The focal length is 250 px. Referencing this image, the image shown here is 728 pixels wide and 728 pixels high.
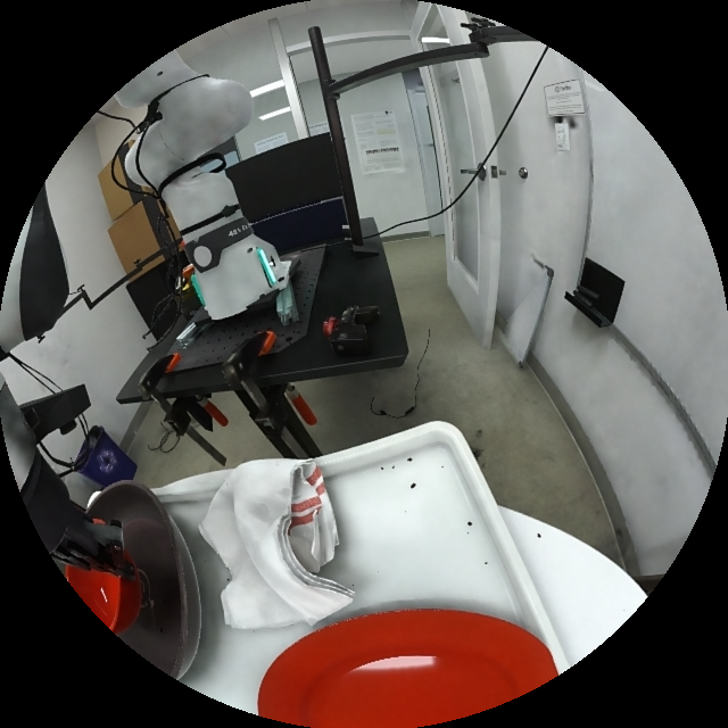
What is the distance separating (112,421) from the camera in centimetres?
118.7

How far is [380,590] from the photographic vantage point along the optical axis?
163mm

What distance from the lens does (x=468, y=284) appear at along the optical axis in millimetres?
1450

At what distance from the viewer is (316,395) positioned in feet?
4.533

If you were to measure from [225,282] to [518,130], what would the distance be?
132.7 centimetres

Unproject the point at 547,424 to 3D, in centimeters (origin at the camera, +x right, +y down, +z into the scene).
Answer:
(85.2, 28.2, 93.6)

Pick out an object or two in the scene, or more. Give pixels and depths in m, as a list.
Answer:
- white towel (275, 527): 0.164 m

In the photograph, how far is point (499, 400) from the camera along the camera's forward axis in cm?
110.6

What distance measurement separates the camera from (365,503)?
23.5 cm

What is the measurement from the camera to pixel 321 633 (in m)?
0.121

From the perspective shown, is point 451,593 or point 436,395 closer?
point 451,593

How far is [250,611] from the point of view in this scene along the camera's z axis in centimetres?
14.0

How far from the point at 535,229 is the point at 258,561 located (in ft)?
4.515

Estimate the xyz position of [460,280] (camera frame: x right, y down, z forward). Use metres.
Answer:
(0.665, -0.578, 1.601)

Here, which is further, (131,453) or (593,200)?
(131,453)

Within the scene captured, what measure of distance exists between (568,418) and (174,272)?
8.475ft

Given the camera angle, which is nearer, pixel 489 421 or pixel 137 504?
pixel 137 504

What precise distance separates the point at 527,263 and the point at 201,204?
4.373 ft
